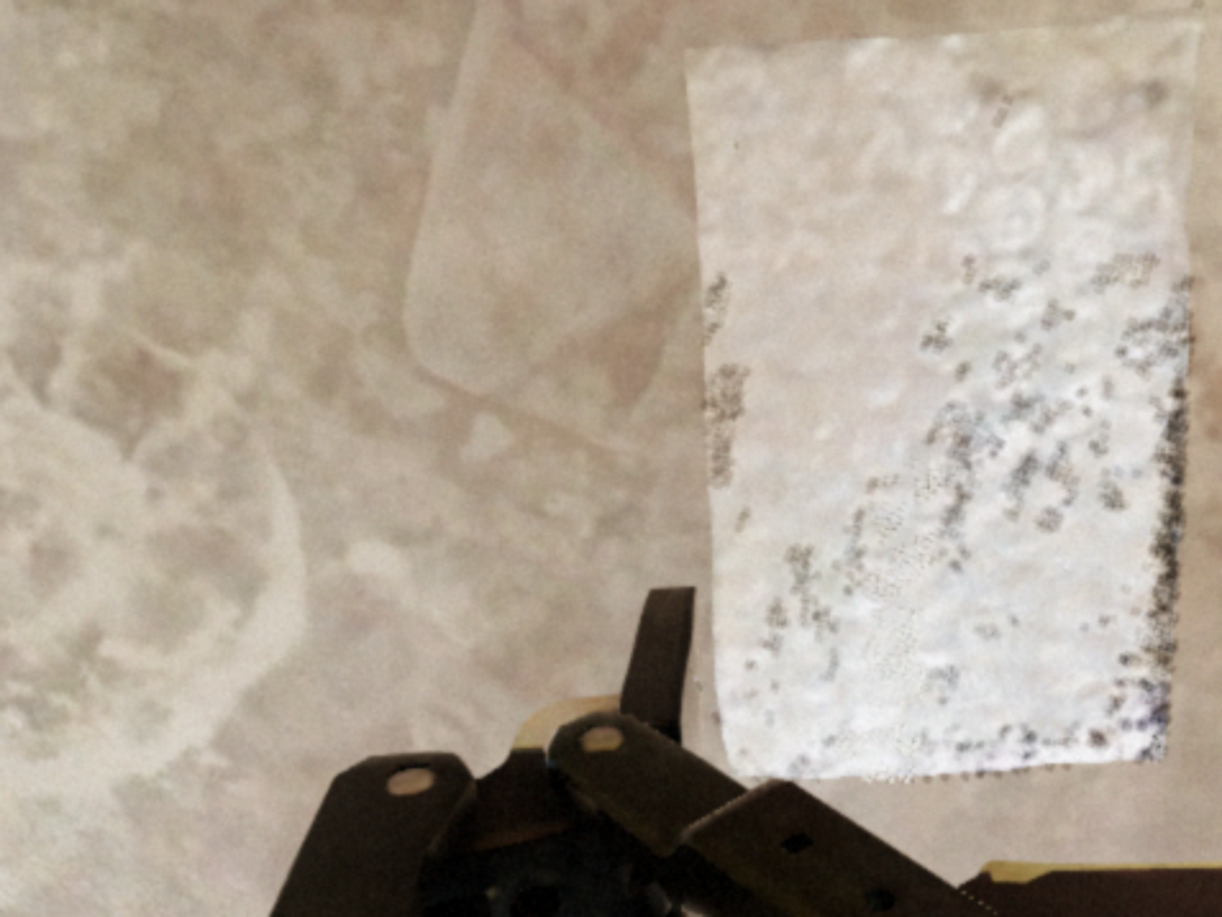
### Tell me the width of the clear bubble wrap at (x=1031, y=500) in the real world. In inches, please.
Around 3.2 inches.

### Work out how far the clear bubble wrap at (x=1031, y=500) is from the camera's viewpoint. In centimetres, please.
Around 17.8 centimetres.

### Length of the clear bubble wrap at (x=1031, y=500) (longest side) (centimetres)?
Around 12.6 centimetres.

